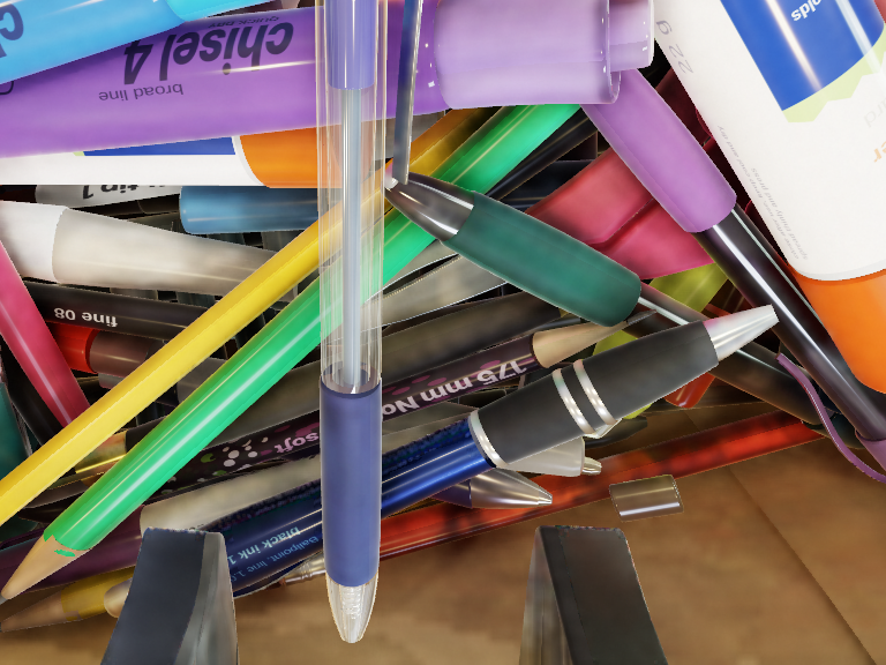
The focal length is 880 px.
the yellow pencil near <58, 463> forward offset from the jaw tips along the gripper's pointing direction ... 0.073m
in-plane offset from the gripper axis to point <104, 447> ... left by 0.055m, down by 0.044m
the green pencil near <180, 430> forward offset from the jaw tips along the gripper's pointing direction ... 0.072m
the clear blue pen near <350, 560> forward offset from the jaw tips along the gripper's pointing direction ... 0.053m
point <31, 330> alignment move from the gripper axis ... left by 0.070m, down by 0.023m
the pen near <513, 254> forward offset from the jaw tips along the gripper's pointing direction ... 0.068m
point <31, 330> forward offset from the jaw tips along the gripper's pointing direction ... 0.098m
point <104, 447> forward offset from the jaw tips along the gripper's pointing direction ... 0.088m
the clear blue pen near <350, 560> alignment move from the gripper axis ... left by 0.004m, down by 0.043m
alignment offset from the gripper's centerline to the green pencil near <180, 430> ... left by 0.035m, down by 0.029m
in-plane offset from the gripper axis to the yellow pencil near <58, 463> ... left by 0.059m, down by 0.037m
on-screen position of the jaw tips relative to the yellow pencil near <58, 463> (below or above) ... below
